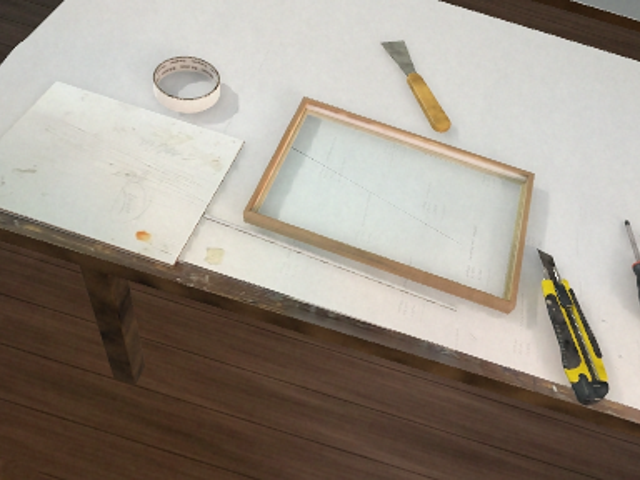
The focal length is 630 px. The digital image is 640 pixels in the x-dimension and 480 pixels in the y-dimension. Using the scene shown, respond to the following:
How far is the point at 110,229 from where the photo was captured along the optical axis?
2.234ft

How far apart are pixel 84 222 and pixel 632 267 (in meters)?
0.637

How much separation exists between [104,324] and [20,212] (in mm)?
470

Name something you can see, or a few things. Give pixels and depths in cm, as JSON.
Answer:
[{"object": "white masking tape roll", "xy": [184, 62], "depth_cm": 83.9}, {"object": "white stained board", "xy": [130, 197], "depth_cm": 70.9}]

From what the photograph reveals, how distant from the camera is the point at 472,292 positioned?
68.1cm

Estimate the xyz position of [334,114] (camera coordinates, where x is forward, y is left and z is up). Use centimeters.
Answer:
(82.5, -1.9, 16.6)

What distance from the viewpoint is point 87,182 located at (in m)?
0.713

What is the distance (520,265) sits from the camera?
71.2cm

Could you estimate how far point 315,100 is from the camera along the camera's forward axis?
825 millimetres

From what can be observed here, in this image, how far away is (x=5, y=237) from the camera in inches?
26.89

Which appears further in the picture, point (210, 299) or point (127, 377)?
point (127, 377)

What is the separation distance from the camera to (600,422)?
658mm

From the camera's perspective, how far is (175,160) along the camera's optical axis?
29.53 inches

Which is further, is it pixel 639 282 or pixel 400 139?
pixel 400 139

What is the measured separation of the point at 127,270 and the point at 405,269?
299mm

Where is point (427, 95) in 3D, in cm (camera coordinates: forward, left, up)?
(87.4, -15.1, 20.2)

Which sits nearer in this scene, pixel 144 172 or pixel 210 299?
pixel 210 299

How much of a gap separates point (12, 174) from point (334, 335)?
40.0 cm
